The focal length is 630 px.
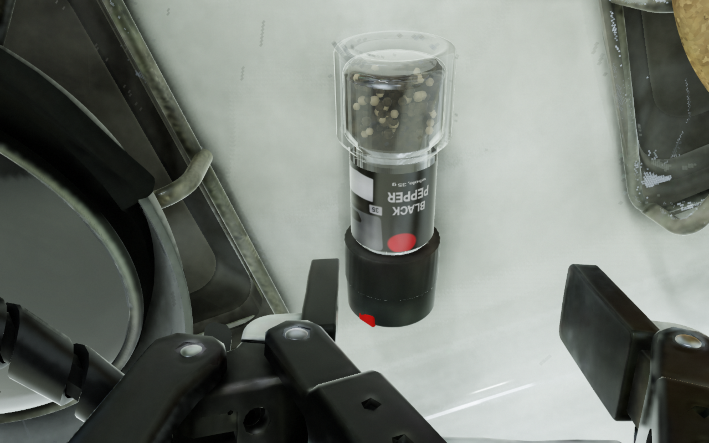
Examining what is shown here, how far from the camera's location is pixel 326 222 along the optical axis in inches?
11.35

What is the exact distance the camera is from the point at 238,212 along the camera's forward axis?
0.282 m

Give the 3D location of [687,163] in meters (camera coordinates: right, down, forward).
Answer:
(0.154, -0.027, 0.290)

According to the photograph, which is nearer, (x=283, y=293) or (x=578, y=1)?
(x=578, y=1)

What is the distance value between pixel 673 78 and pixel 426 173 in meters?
0.132

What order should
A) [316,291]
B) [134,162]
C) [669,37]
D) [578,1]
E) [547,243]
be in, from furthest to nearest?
[547,243] → [669,37] → [578,1] → [134,162] → [316,291]

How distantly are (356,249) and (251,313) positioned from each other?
82 mm

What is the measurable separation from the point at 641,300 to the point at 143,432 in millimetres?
289

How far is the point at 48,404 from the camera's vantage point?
9.84 inches

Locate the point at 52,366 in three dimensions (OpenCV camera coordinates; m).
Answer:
(-0.054, 0.026, 0.112)

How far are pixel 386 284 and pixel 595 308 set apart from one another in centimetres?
12.3

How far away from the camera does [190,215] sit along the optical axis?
299mm

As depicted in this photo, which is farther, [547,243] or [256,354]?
[547,243]

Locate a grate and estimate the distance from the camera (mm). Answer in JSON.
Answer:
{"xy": [155, 78], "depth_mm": 240}

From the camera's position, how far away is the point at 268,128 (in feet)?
0.864

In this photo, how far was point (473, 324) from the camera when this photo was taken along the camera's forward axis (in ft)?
1.064

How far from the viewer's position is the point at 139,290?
0.207 m

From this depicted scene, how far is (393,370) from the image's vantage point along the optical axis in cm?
33.2

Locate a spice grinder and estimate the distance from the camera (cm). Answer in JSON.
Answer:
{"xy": [378, 104], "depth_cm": 21.6}
